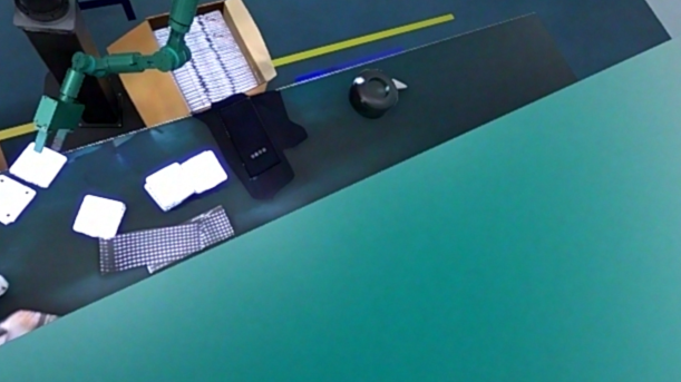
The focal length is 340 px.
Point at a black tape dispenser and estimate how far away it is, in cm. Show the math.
Position in the image: (363, 96)
Edges: (355, 110), (389, 76)
Size in the image = √((389 − 355)² + (110 − 76)²) = 48 px
Physical size ≈ 21.5 cm
Depth = focal length × physical size / size in the image = 340 × 21.5 / 48 = 152.3 cm
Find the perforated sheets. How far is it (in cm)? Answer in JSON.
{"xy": [168, 244], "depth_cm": 117.5}
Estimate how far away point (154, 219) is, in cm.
118.7
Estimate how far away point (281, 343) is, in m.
0.646
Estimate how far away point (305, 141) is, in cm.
143.5
